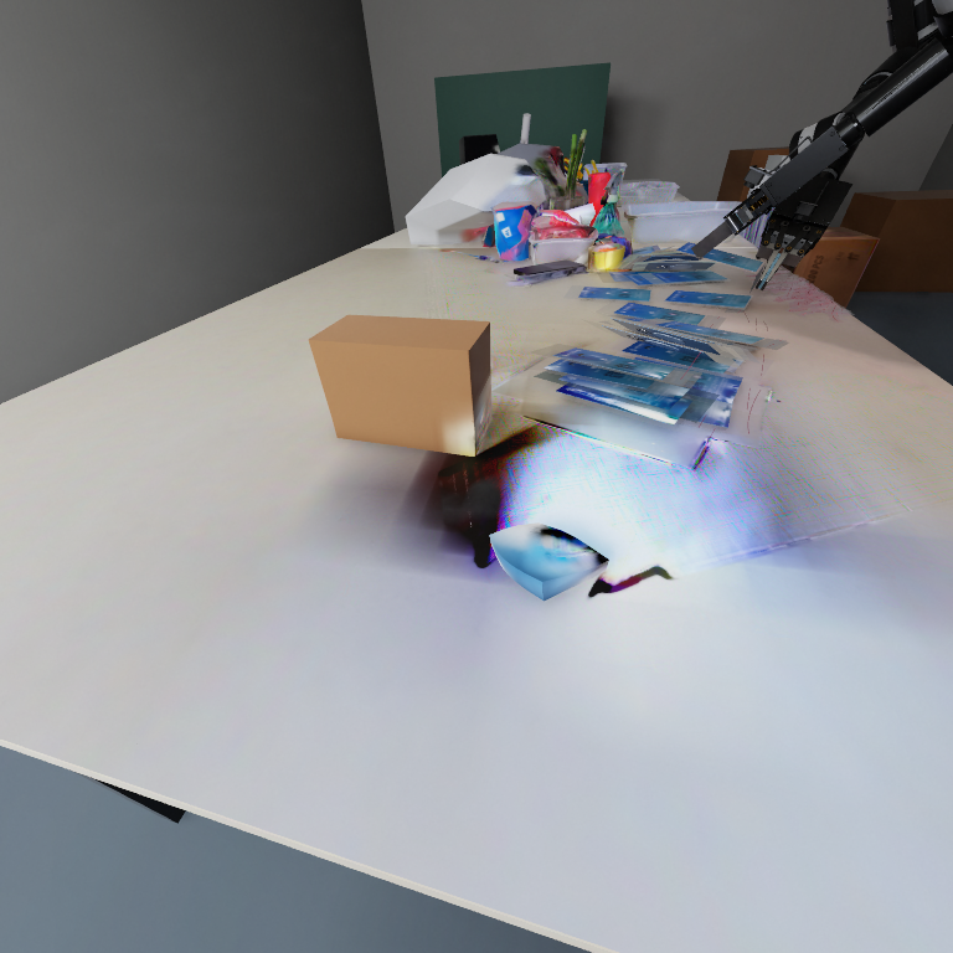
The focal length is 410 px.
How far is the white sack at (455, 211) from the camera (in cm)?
127.1
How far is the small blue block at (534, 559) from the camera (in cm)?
29.2
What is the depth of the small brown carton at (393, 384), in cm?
41.5
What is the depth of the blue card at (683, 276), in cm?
87.6
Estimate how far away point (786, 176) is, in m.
0.605
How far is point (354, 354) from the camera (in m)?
0.387
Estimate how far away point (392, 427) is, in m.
0.429
